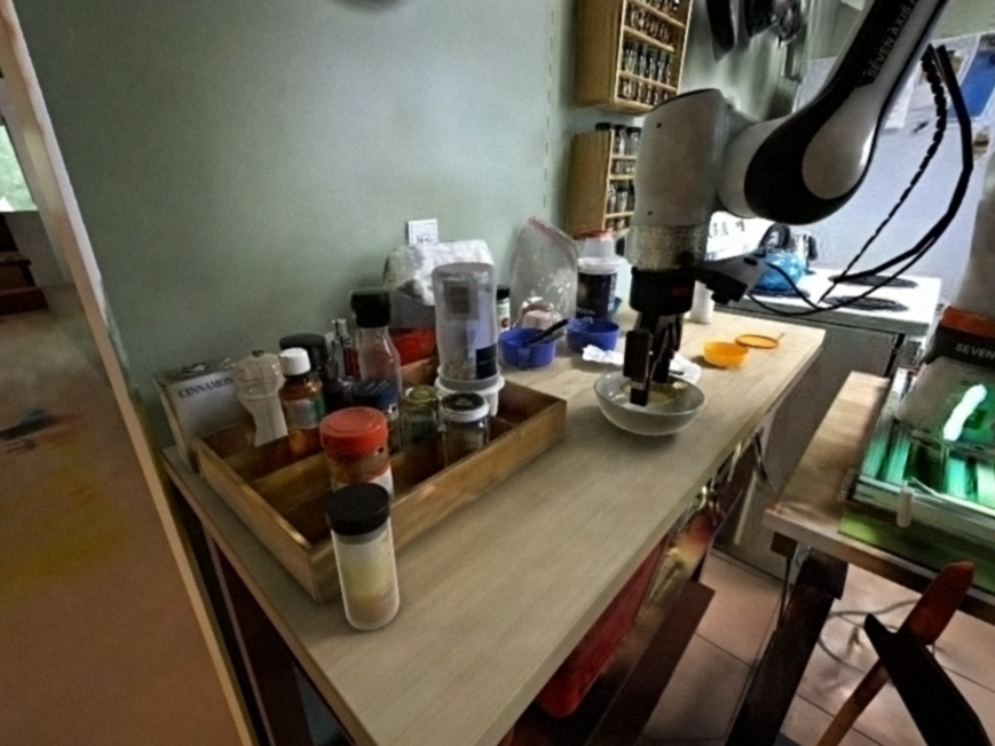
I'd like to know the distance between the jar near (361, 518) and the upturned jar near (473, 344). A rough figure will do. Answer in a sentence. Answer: I get 30 cm.
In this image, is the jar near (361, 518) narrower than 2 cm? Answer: no
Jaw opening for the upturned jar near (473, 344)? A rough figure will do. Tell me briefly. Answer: Probably around 8 cm.
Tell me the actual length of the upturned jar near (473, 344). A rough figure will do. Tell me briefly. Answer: Roughly 15 cm at its longest.
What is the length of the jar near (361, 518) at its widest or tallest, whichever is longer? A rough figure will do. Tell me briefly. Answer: 11 cm, roughly.
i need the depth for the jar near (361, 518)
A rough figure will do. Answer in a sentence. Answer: The depth is 30 cm.
